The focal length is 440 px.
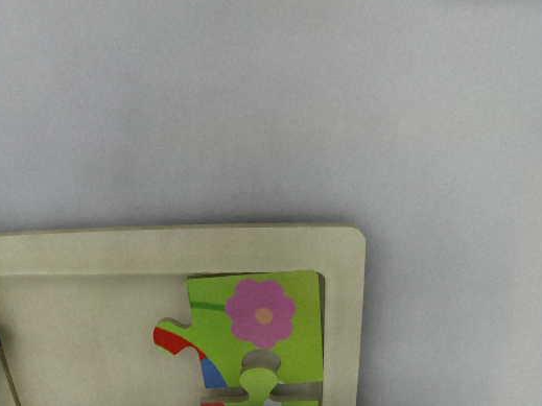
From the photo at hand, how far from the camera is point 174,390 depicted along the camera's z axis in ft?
0.341

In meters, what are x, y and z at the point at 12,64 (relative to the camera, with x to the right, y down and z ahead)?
(-0.062, -0.036, 0.092)

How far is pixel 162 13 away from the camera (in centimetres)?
9.0

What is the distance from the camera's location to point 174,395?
10.4cm

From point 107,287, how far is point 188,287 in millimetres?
21

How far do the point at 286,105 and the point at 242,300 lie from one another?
0.043 m

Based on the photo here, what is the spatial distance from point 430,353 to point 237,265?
0.180 ft

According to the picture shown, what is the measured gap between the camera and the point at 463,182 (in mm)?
96

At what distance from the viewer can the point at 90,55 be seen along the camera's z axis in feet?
0.303

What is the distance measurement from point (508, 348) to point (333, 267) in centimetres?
5.7

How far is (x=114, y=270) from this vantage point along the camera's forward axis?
0.313ft

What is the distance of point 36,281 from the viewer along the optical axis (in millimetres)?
99

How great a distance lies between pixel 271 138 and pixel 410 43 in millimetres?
37

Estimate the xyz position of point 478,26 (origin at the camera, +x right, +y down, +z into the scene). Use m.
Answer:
(0.046, -0.042, 0.089)

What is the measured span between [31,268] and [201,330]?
44 mm

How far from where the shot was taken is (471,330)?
10.3 cm

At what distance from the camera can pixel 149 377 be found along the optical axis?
10.3cm

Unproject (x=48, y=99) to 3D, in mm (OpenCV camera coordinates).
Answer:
(-52, -26, 94)
